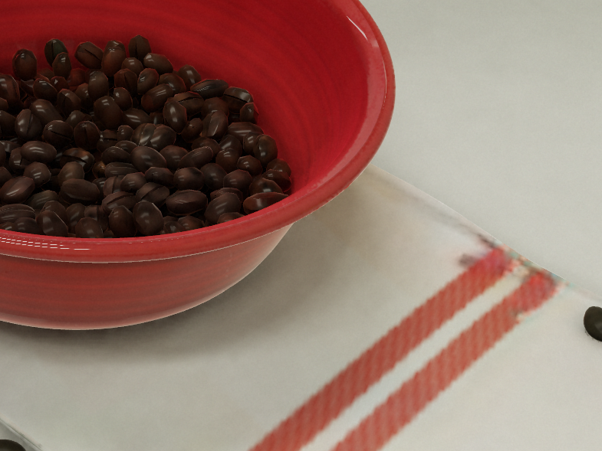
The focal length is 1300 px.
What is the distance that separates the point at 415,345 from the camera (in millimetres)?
344

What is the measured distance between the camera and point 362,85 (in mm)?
342

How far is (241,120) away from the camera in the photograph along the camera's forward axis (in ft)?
1.239

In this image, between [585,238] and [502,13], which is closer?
[585,238]

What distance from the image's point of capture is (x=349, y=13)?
0.362m

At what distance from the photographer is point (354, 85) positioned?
1.138 feet

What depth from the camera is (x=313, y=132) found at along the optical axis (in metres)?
0.363

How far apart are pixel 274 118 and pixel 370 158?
7.6 cm

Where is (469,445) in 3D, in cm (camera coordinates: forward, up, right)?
(31.4, -5.3, 4.0)

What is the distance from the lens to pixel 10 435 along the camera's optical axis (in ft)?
1.015

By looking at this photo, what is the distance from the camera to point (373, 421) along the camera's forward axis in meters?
0.320

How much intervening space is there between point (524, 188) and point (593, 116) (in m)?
0.054

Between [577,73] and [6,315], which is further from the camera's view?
[577,73]

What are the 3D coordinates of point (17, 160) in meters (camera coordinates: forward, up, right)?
(0.361, 0.018, -0.079)

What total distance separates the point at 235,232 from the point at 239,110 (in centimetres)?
10.4

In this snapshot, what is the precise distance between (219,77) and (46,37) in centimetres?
5.5

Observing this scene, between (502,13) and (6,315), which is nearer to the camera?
(6,315)

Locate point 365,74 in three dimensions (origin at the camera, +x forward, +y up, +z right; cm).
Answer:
(34.3, 4.0, 1.7)

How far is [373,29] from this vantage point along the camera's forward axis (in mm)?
355

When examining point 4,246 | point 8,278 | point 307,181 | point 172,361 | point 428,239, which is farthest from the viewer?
point 428,239

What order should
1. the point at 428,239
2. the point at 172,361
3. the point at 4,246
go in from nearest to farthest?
the point at 4,246
the point at 172,361
the point at 428,239
